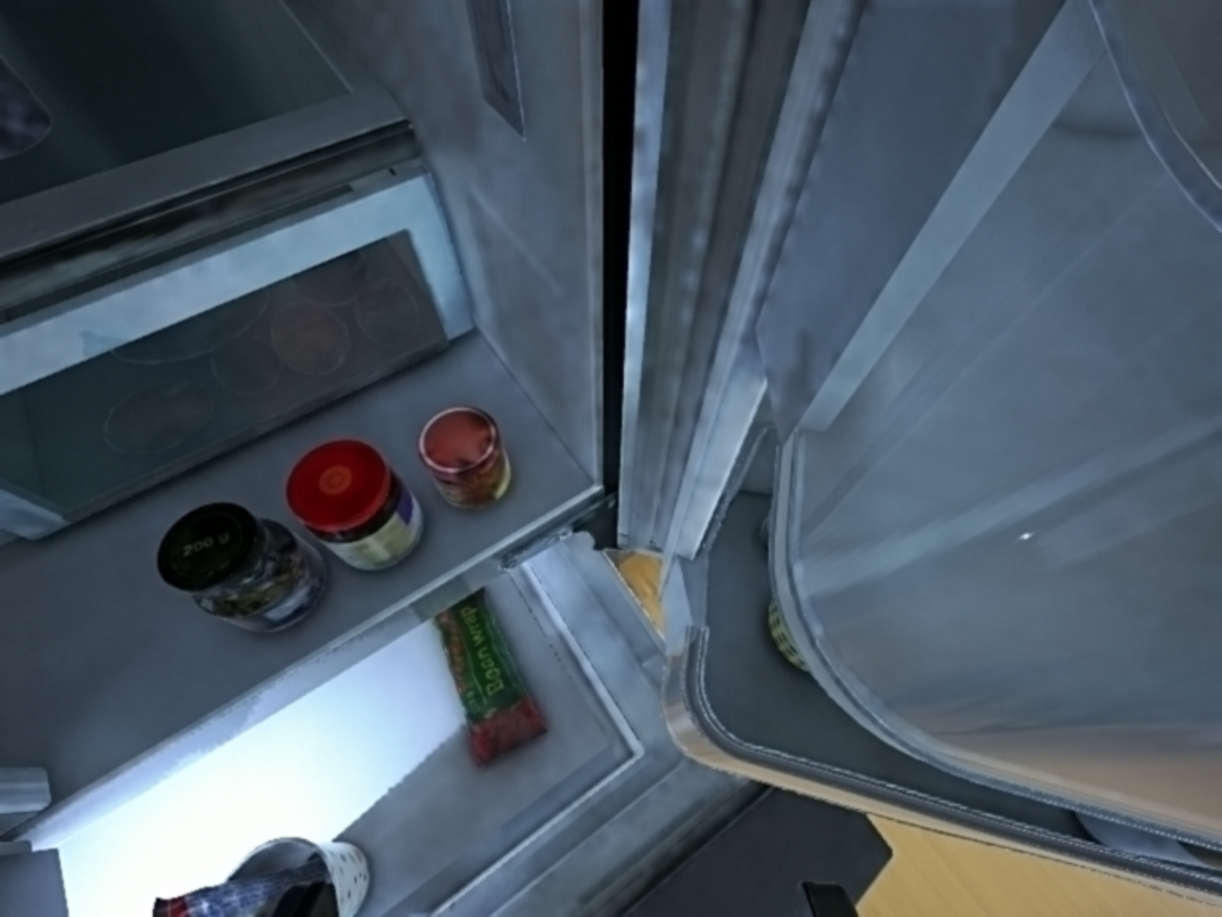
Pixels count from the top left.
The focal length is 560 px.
will need to grip the jar at 444,446, how wide is it
Reply in plain English.

A gripper closing on the jar at 444,446 needs an opening of about 6.0 cm.

Distance of the green food packet at 492,706 from the lens? Reply in plain English.

Looking through the camera, the green food packet at 492,706 is about 54.6 cm away.

Which is farther away in this picture, the jar at 444,446 or the glass jar at 229,538? Reply in plain English.

As for the jar at 444,446 and the glass jar at 229,538, the farther away is the jar.

